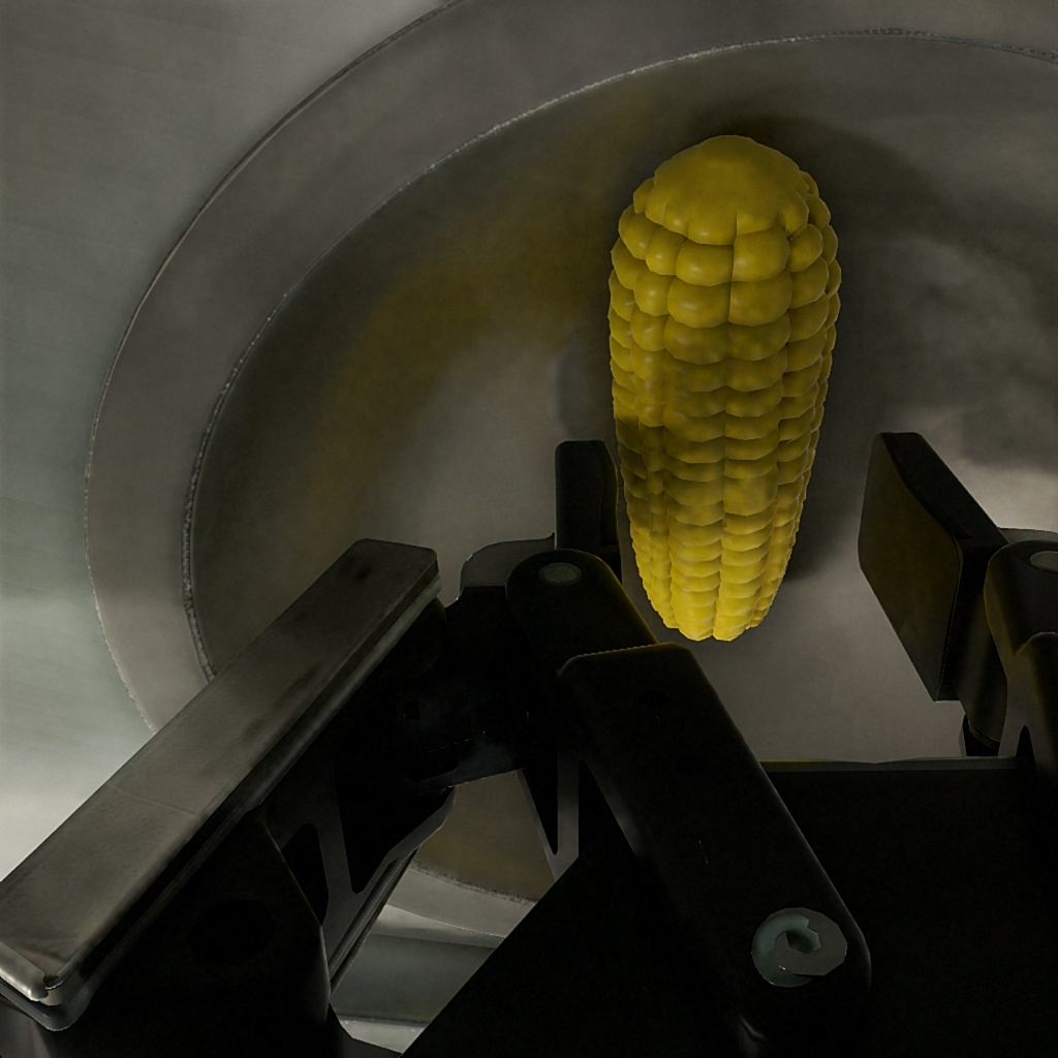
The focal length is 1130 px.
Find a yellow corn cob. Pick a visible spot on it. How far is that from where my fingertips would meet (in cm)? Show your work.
Where the fingertips would meet: at (731, 489), depth ≈ 16.8 cm
Yellow corn cob: at (713, 265), depth ≈ 13.8 cm
Ahead = object depth - fingertip depth = 13.8 - 16.8 = -3.0 cm
Right of the fingertips ≈ -0.8 cm
Down from the fingertips ≈ -2.6 cm
Straight-line distance = √(ahead² + right² + down²) = √((-3.0)² + (-0.8)² + (-2.6)²) = 4.0 cm
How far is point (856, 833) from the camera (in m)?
0.088
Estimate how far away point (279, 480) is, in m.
0.160
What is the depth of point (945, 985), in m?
0.075
